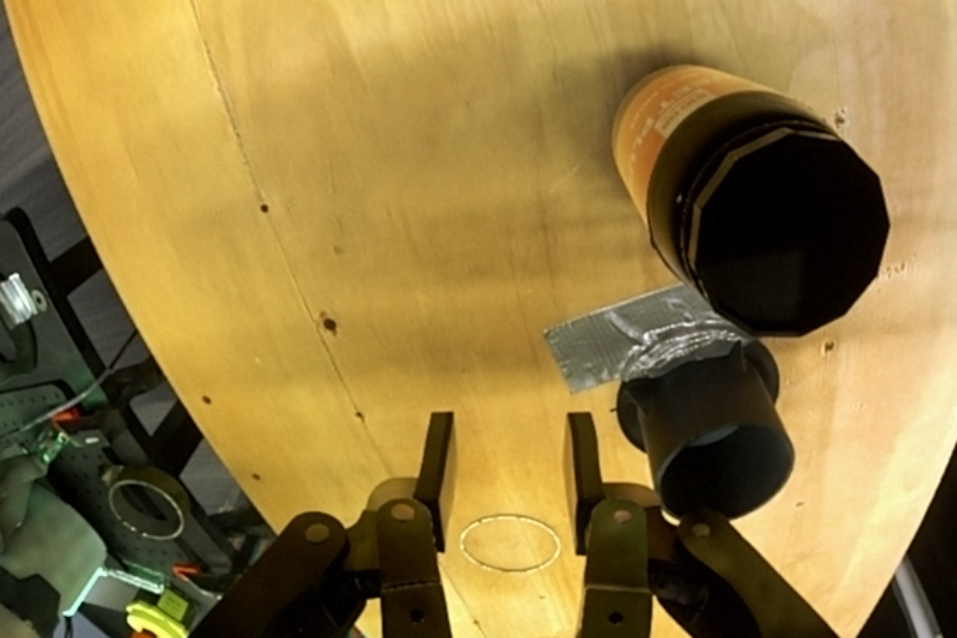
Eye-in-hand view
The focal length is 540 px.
To face the black holder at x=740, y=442 head-on, the hand should translate 5.9 inches right and 4.2 inches down.
According to the wrist camera, the spot at x=580, y=248 sits relative to the claw's center line at 0.4 inches up.
Measured at the fingertips, my distance to the spot at x=462, y=366 is 6.3 inches.
In the gripper's forward direction, the gap from the tips to the black holder measures 4.6 inches.
